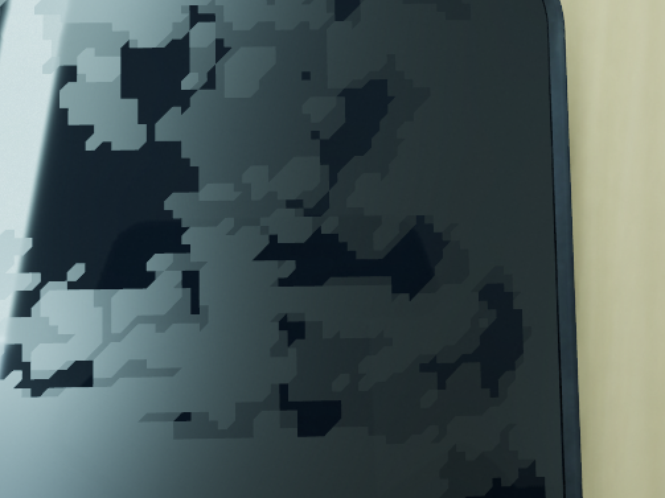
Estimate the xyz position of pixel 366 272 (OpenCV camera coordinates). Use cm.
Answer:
(0.4, 0.3, 9.7)

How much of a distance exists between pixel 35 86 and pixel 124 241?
0.02 metres

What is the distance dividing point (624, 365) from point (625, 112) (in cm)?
3.8

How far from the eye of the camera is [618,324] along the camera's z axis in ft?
0.41

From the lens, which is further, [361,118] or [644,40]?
[644,40]

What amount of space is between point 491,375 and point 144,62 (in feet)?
0.18

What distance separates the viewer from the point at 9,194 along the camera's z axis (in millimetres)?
96

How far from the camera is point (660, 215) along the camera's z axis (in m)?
0.13

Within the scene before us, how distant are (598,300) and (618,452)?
0.02 m

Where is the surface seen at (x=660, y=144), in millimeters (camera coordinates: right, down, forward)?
(49, -16, 127)

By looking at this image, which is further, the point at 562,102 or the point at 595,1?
the point at 595,1

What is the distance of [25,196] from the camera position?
9.7 cm

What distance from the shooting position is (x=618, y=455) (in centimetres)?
12.3

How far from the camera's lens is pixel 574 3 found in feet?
0.42

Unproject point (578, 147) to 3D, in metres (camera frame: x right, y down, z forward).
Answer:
(0.037, -0.015, 0.127)

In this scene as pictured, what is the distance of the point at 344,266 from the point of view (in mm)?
97

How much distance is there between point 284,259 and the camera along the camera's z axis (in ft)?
0.32

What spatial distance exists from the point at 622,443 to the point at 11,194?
90mm

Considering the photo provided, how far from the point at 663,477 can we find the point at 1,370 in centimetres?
9.1

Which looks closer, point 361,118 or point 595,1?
point 361,118

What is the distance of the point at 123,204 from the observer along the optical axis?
0.10 metres
